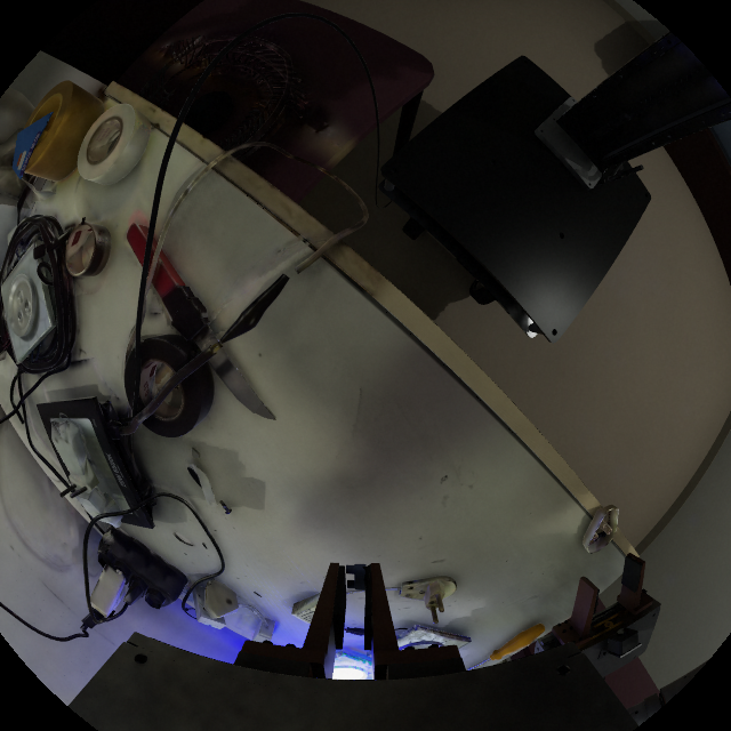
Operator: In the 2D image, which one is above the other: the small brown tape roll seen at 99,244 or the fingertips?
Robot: In the 2D image, the small brown tape roll seen at 99,244 is above the fingertips.
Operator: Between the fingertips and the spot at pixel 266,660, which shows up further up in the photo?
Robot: The fingertips are further up in the photo.
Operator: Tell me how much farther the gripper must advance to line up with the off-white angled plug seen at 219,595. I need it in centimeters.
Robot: 8.6 centimeters more.
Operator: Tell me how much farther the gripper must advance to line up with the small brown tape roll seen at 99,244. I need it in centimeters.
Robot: 2.6 centimeters more.
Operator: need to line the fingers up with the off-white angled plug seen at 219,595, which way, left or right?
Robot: Should be left.
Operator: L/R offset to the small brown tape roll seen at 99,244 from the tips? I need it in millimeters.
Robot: I'd say 185 millimeters left.
